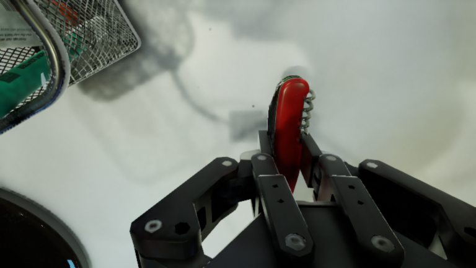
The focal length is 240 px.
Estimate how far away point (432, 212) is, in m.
0.094
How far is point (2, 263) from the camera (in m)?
0.236
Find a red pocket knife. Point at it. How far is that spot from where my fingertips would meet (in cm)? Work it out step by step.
Where the fingertips would meet: at (281, 143), depth ≈ 16.9 cm
Red pocket knife: at (281, 134), depth ≈ 15.0 cm
Forward = object depth - fingertip depth = 15.0 - 16.9 = -1.9 cm
Right of the fingertips ≈ -0.4 cm
Down from the fingertips ≈ -0.7 cm
Distance = sqrt(forward^2 + right^2 + down^2) = sqrt((-1.9)^2 + (-0.4)^2 + (-0.7)^2) = 2.1 cm
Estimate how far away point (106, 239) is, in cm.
25.3
